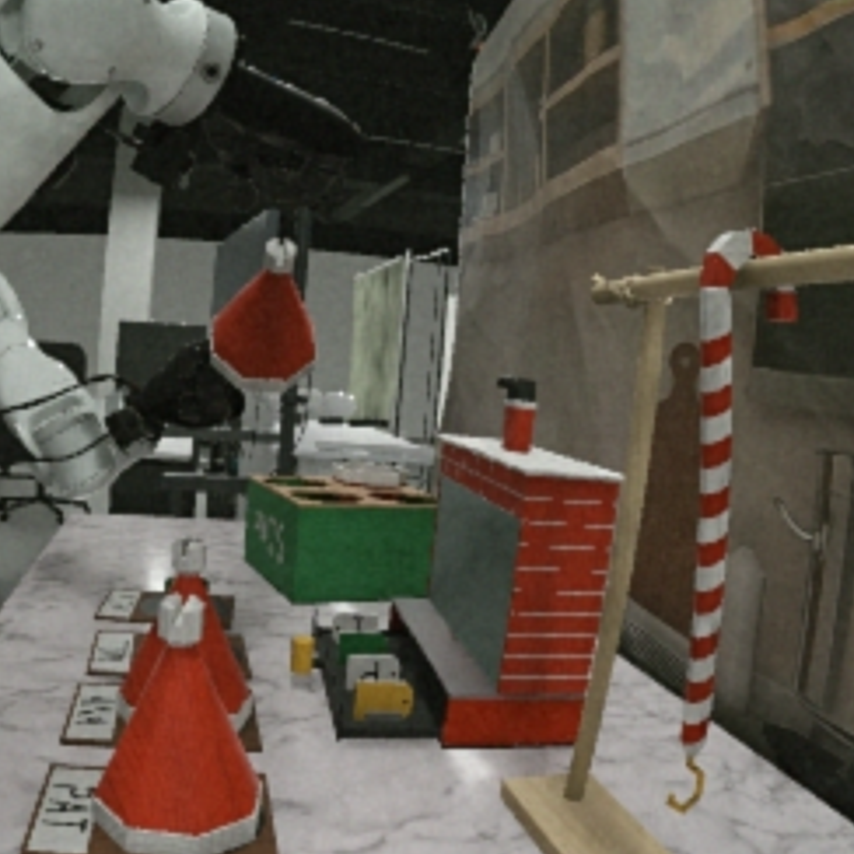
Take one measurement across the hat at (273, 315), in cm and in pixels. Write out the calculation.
Physical span ≈ 8.6 cm
Endpoints: (220, 315), (308, 315)
Span in the image = 308 - 220 = 88 px
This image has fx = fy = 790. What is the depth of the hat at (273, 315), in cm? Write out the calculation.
Distance from the camera = focal length * physical span / span in the image = 790 * 8.6 / 88 = 77.2 cm
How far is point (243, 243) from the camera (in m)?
1.550
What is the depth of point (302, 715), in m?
0.660
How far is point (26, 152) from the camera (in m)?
0.367
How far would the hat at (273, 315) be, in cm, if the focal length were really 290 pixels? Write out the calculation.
Distance from the camera = focal length * physical span / span in the image = 290 * 8.6 / 88 = 28.3 cm
